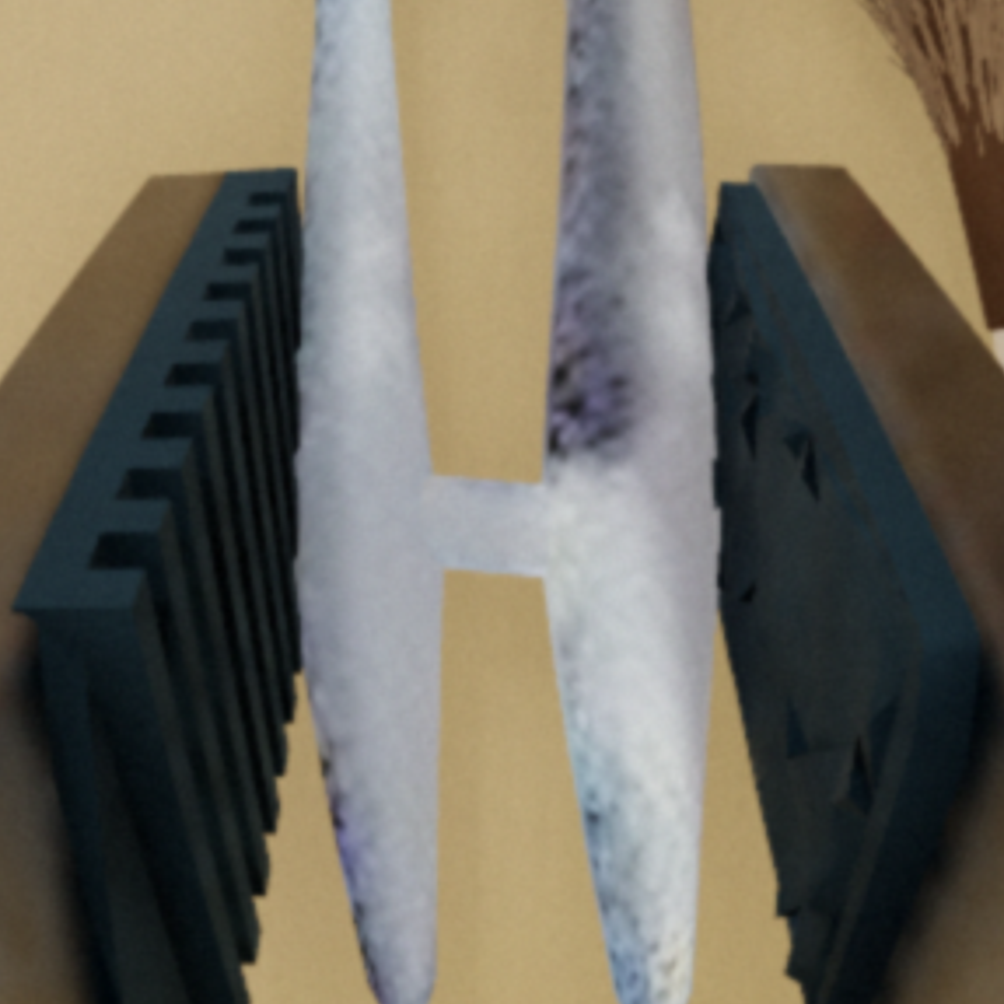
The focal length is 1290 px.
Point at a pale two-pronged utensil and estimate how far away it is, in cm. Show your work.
Position in the image: (365, 610)
Endpoints: (305, 278), (705, 278)
Apparent size = 705 - 305 = 400 px
True size ≈ 2.3 cm
Distance from the camera = focal length * true size / apparent size = 1290 * 2.3 / 400 = 7.4 cm
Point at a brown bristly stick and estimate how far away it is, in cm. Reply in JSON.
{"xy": [956, 57], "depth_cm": 8.0}
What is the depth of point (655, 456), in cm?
6.9
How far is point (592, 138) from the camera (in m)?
0.072
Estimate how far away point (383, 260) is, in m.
0.073
